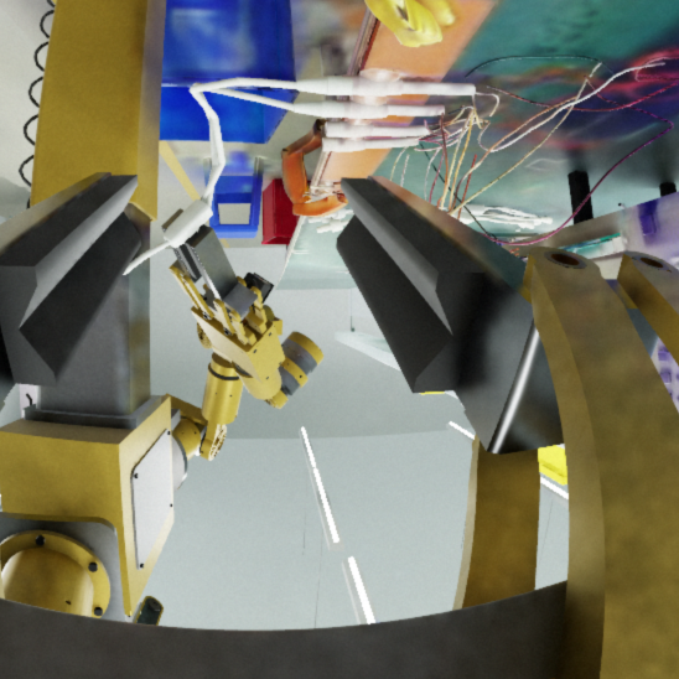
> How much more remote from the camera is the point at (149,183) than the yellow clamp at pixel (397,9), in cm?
By about 46.0 cm.
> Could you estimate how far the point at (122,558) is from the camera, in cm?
Roughly 49.1 cm from the viewpoint.
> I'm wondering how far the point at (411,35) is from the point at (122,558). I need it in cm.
About 59.4 cm.
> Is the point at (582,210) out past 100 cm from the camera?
No.
